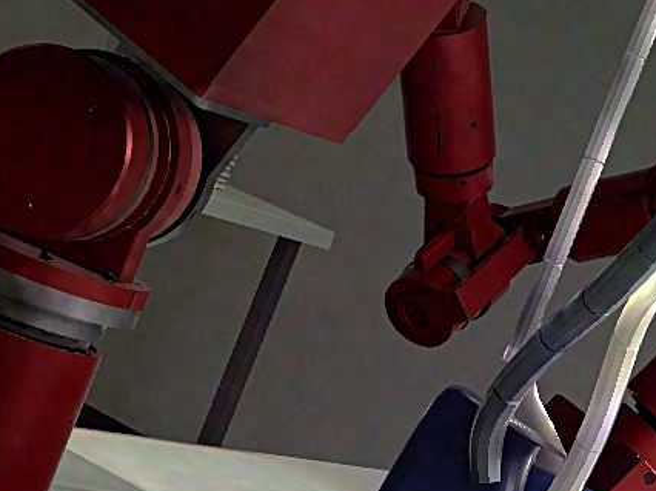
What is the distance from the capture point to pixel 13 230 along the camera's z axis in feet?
3.86

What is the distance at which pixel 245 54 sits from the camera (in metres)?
1.09

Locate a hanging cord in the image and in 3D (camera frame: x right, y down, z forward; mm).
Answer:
(564,245), at (83, 0, 735)

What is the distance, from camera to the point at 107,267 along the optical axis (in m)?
1.23

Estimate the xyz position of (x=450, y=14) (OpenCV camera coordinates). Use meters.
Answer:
(0.094, -0.178, 1.615)

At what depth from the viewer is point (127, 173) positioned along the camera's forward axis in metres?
1.16

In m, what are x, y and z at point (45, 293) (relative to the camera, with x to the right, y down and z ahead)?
(-0.158, 0.027, 1.192)

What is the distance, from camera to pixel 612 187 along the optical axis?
1.68 m

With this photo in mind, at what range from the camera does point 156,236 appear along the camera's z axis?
1296 mm

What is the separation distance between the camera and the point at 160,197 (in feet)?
4.01

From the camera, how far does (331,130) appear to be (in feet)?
4.31
